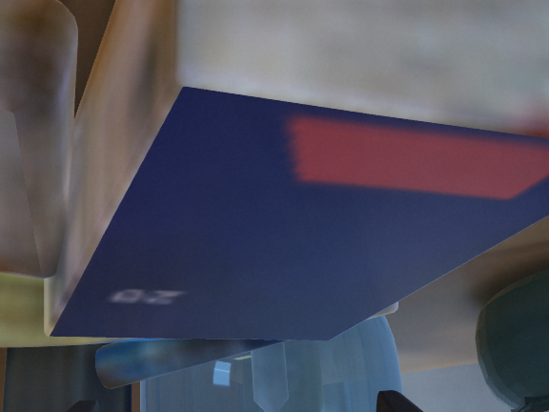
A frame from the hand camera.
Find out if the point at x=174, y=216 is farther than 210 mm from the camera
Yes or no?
No

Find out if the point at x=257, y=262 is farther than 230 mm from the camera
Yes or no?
No

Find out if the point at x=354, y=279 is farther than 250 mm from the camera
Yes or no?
No

